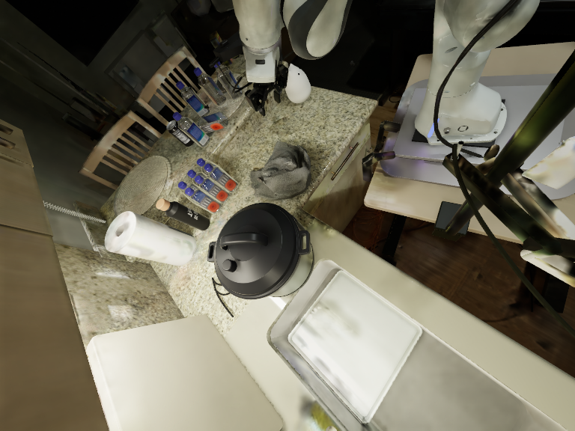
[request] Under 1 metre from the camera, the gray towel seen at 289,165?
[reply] yes
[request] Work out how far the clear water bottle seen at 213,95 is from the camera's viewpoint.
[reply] 1.034 metres
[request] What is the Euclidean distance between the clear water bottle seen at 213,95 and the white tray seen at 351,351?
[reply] 1.237 metres
